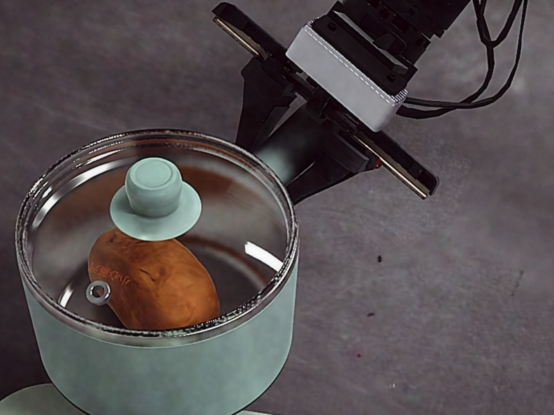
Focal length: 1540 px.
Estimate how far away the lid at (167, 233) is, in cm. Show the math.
Actual size ~ 15.5 cm
Opposite edges: (15, 233), (296, 233)
Size in the image = 296 - 15 = 281 px
Depth = focal length * actual size / size in the image = 1540 * 15.5 / 281 = 84.9 cm
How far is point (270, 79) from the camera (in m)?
0.918
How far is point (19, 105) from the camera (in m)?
1.198
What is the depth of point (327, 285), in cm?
108.6
